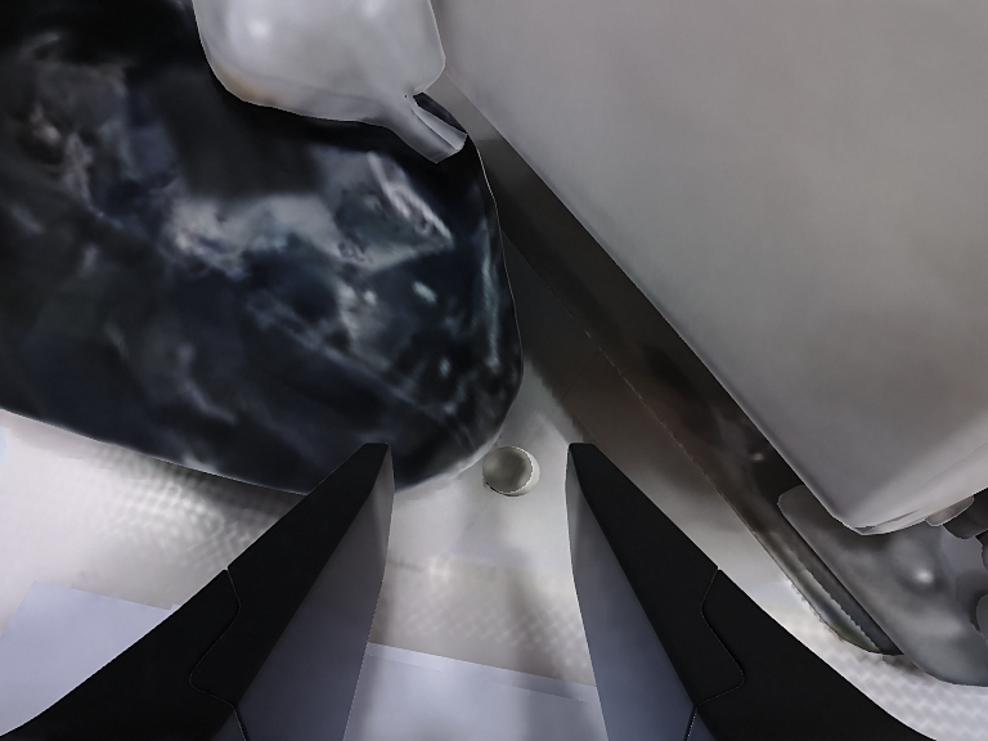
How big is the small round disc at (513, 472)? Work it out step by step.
Physical span ≈ 1.5 cm
Opposite edges: (486, 459), (536, 483)
Span in pixels = √((536 − 486)² + (483 − 459)²) = 55 px
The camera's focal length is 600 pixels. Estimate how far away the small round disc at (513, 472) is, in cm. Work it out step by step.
Distance from the camera = focal length × physical span / span in pixels = 600 × 1.5 / 55 = 16.4 cm
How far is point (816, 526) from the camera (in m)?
0.14
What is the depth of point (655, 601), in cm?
6.2
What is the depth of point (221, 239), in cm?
15.0
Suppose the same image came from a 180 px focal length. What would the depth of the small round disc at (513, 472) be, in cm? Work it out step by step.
Distance from the camera = focal length × physical span / span in pixels = 180 × 1.5 / 55 = 4.9 cm
